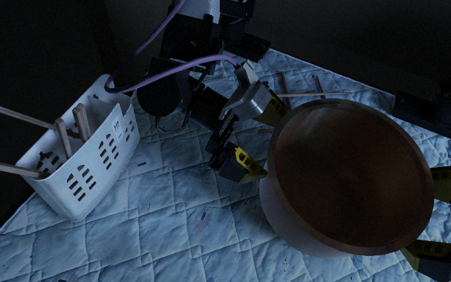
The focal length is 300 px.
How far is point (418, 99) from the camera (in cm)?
69.4
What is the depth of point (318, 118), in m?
0.490
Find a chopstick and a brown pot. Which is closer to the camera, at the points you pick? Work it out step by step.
Chopstick: at (13, 114), depth ≈ 36.2 cm
Brown pot: at (342, 168), depth ≈ 55.4 cm
Compare the depths: 36.2 < 55.4
Answer: chopstick
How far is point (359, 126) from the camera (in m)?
0.489
